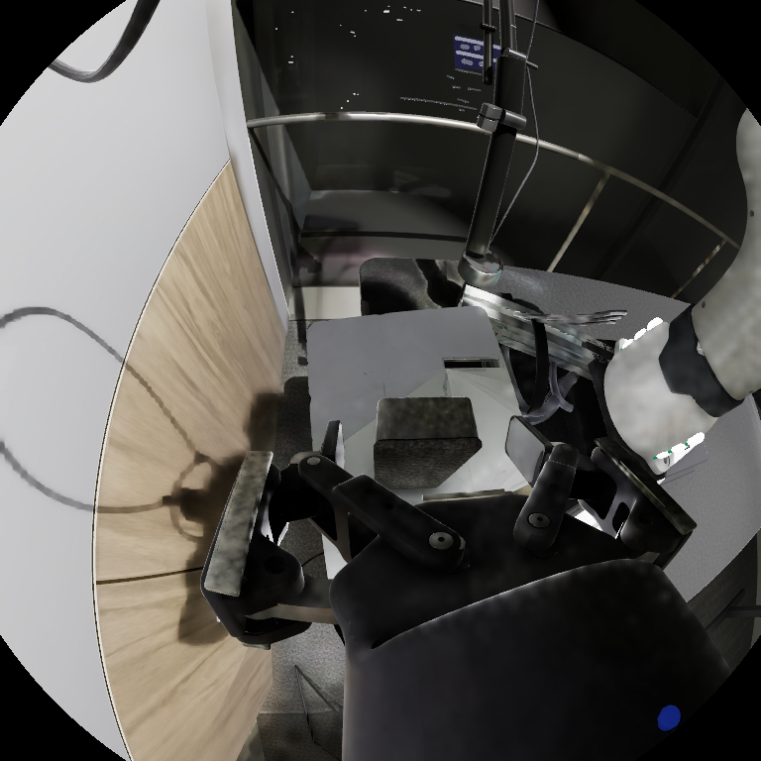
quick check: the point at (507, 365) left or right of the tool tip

right

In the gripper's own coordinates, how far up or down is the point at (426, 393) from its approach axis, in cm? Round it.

down by 3

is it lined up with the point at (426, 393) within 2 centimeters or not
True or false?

false

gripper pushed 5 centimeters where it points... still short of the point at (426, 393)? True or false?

true

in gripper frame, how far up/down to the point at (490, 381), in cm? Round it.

down by 2

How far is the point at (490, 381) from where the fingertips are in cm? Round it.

16

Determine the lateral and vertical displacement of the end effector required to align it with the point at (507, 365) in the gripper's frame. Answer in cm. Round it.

right by 13 and down by 2

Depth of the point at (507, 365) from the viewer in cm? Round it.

36

